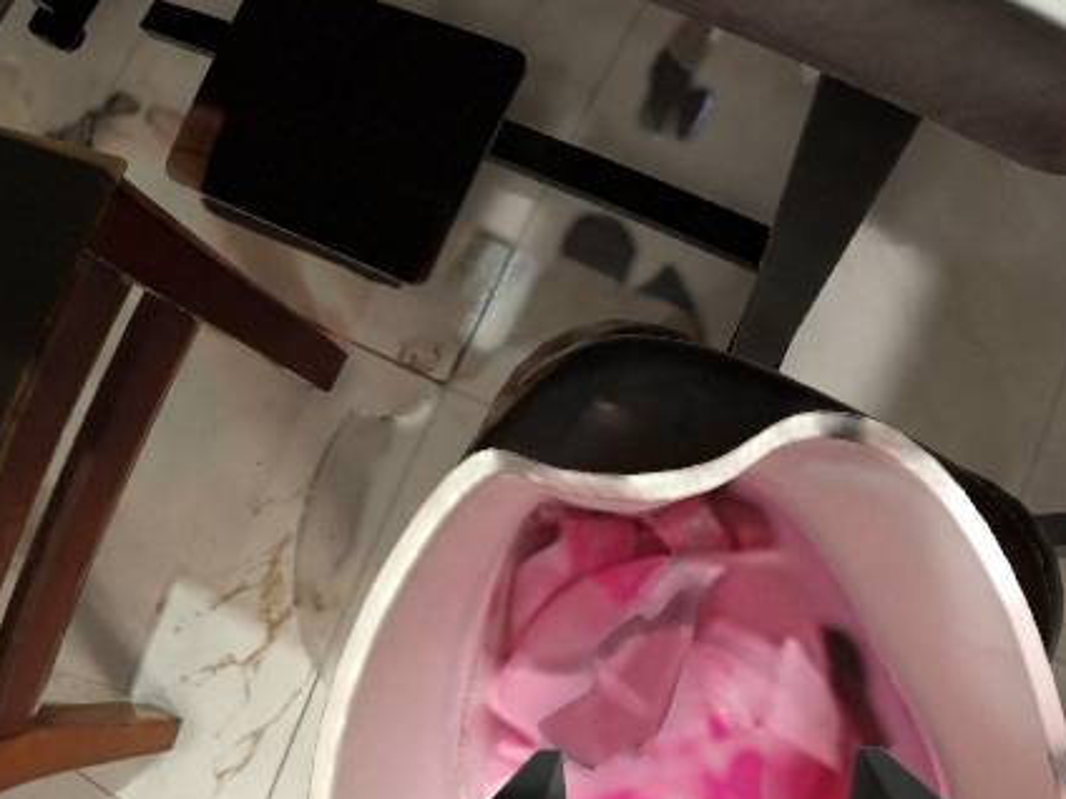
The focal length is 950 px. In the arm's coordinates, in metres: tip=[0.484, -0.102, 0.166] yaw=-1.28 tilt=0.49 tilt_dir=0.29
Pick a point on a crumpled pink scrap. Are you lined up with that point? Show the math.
Crumpled pink scrap: at (624, 654)
Spot straight below the gripper: (684, 633)
Error right in the picture ≈ -0.020 m
Error up in the picture ≈ -0.008 m
Picture right, in the arm's axes = (cos(yaw), sin(yaw)) = (cos(-1.28), sin(-1.28)) = (0.287, -0.958)
Picture up, in the arm's axes = (-sin(yaw), cos(yaw)) = (0.958, 0.287)
Move = error right · picture right + error up · picture up = -0.020 · (0.287, -0.958) + (-0.008) · (0.958, 0.287) = (-0.013, 0.017) m
Target = tip + move = (0.484, -0.102) + (-0.013, 0.017) = (0.471, -0.085) m
Distance to move = √((-0.013)² + 0.017²) = 0.021 m
Lined up (within 0.02 m)? 0.021 ≥ 0.02, so no
